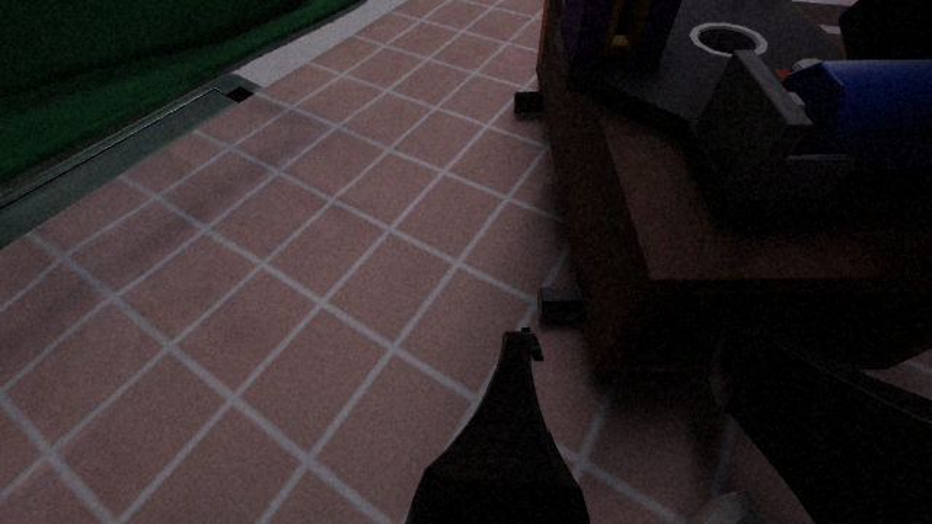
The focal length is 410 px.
Vertical offset of the spot at (x=427, y=24) w.r.t. gripper axis, gripper frame. Reply in plain English.
Answer: The spot at (x=427, y=24) is 118mm up.
Teleop here — fingers closer to the spot at (x=760, y=318) or the spot at (x=95, y=309)? Reply in plain English.
Answer: Looks like the spot at (x=760, y=318).
Tell me whether the jaws would still fall short of the spot at (x=427, y=24) once pushed 500mm along their axis.
Answer: No.
Could you work out how far sideways the hand needs to shift to line up with the spot at (x=427, y=24)? Reply in plain English.
Answer: 75mm to the left or so.
